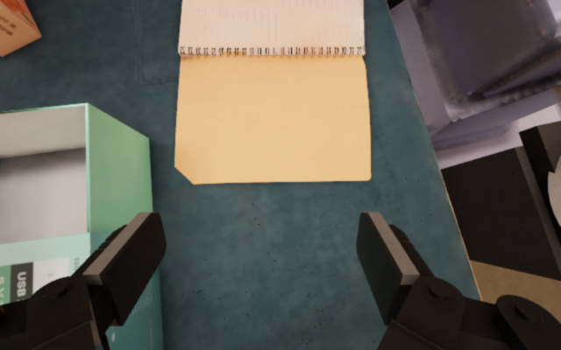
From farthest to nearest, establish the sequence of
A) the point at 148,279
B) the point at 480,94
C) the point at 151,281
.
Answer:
1. the point at 480,94
2. the point at 151,281
3. the point at 148,279

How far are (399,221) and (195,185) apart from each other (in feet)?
0.700

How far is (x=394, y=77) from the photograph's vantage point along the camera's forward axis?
29.4cm

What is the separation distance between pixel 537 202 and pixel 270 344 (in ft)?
1.007

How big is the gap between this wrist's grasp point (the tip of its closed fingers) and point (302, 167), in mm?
160

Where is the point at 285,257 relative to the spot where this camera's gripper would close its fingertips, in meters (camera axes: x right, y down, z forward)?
(0.013, 0.061, 0.144)

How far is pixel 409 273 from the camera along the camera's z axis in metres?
0.077

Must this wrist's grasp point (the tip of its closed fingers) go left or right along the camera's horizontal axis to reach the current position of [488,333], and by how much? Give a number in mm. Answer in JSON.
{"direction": "right", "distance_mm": 59}

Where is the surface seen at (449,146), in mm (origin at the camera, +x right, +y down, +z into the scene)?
(406, -69, 636)

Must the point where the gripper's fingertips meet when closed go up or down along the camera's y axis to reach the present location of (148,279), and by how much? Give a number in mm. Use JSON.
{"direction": "down", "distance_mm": 19}

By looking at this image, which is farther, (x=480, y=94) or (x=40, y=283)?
(x=480, y=94)

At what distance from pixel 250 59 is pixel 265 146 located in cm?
10.1

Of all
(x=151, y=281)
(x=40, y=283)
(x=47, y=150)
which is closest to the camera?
(x=40, y=283)

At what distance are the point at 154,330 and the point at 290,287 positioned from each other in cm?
12.9

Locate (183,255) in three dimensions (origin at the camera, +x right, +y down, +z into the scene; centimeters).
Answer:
(-9.7, 8.1, 26.5)

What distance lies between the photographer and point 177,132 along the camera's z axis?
281 mm

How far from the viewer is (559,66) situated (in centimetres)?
34.7

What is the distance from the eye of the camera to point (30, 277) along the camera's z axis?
0.556 feet

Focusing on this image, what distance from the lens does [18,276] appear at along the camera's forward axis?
6.67 inches

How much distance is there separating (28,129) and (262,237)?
8.77 inches

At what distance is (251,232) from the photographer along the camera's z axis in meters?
0.268

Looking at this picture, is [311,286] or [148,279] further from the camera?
[311,286]

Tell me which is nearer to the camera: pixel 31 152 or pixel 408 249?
pixel 408 249

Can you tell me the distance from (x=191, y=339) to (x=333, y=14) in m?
0.374

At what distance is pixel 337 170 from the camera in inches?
10.82

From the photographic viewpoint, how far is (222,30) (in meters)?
0.297

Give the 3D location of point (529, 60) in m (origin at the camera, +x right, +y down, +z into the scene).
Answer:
(0.303, -0.139, 0.321)
